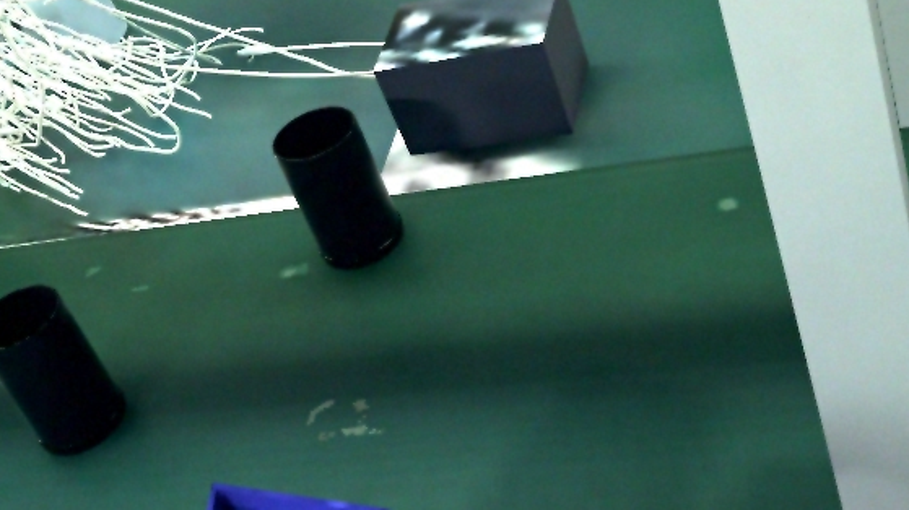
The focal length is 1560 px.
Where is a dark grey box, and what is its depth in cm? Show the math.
Position in the image: (496, 78)
Endpoints: (380, 88), (585, 50)
Size in the image = sqrt((585 - 380)**2 + (88 - 50)**2) = 208 px
Real size ~ 16.1 cm
Depth = focal length * real size / size in the image = 1560 * 16.1 / 208 = 120.8 cm
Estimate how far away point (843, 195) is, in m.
0.50
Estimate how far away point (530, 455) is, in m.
0.90
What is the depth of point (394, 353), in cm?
100.9
